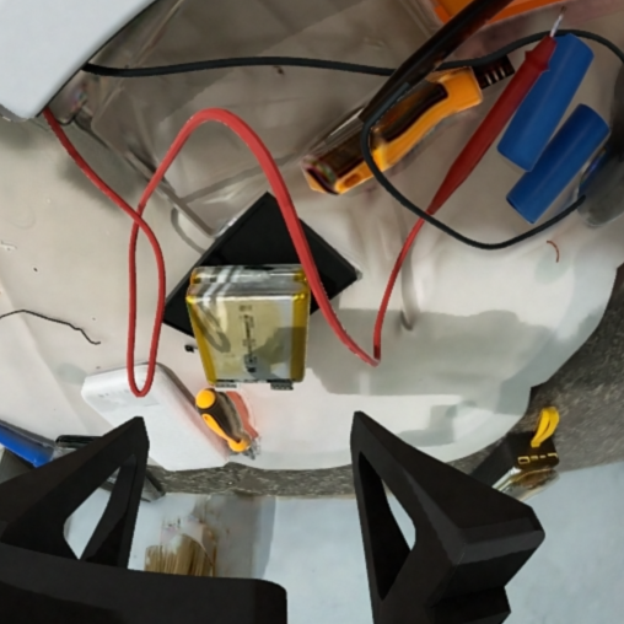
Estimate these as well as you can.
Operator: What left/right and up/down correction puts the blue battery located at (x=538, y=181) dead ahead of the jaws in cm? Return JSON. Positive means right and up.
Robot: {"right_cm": 12.2, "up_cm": 9.2}
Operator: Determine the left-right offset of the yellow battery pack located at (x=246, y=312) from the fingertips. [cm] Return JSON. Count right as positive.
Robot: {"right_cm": -0.2}
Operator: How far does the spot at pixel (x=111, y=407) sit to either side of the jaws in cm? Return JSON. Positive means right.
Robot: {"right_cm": -10.5}
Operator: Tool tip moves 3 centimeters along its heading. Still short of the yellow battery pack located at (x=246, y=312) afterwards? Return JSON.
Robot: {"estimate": true}
